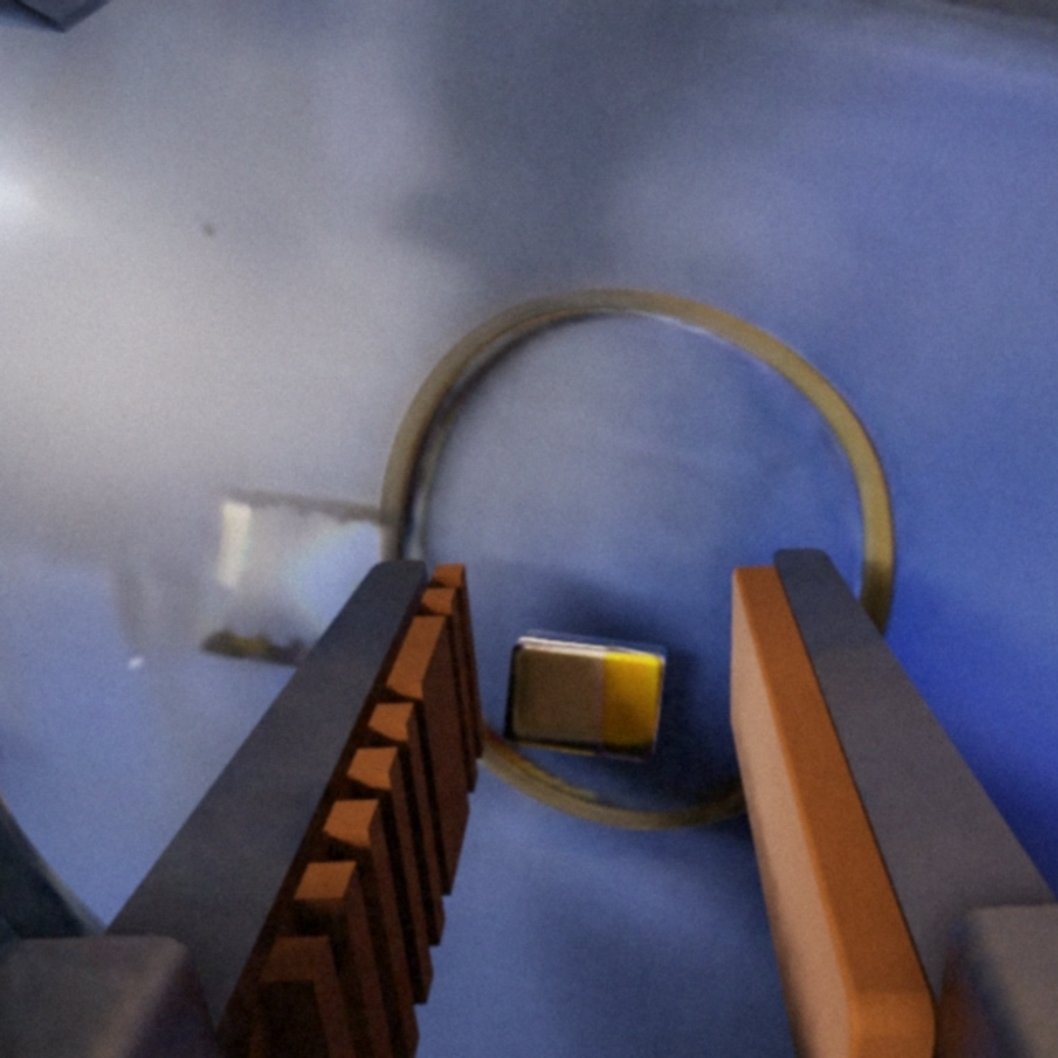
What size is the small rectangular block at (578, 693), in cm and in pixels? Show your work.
Actual span ≈ 1.3 cm
Opposite edges: (507, 685), (659, 704)
Apparent span = √((659 − 507)² + (704 − 685)²) = 153 px
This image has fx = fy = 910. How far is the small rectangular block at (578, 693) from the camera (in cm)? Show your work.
Depth = focal length × actual span / apparent span = 910 × 1.3 / 153 = 7.7 cm
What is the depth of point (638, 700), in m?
0.07
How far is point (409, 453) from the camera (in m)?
0.08
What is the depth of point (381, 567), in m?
0.07
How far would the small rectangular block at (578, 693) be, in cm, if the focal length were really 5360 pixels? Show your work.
Depth = focal length × actual span / apparent span = 5360 × 1.3 / 153 = 45.5 cm
